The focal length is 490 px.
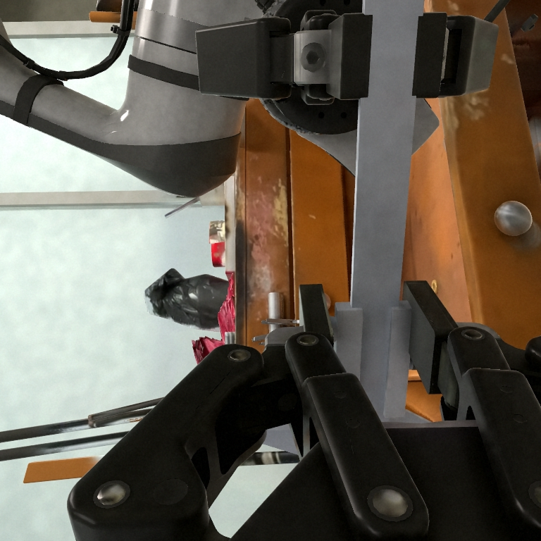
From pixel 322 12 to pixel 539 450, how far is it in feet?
0.55

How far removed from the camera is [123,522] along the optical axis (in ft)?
0.27

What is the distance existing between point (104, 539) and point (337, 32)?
0.14 meters

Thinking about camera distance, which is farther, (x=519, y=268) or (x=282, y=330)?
(x=519, y=268)

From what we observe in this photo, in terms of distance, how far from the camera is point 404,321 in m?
0.17

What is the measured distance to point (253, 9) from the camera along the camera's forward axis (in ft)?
1.13

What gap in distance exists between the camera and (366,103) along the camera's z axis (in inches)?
5.52

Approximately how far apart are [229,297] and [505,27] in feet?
1.60

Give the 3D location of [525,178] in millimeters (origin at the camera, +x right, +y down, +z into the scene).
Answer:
(224, -81, 431)

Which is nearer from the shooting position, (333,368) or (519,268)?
(333,368)

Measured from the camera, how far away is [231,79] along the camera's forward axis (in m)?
0.20

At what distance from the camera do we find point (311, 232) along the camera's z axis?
2.333 feet

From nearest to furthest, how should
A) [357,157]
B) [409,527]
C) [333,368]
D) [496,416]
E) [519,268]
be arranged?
[409,527], [496,416], [333,368], [357,157], [519,268]

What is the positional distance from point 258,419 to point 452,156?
0.38 metres

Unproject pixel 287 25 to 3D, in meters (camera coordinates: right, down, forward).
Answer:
(0.006, -0.087, 0.174)

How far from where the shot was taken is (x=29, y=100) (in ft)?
1.22

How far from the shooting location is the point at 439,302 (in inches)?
6.15
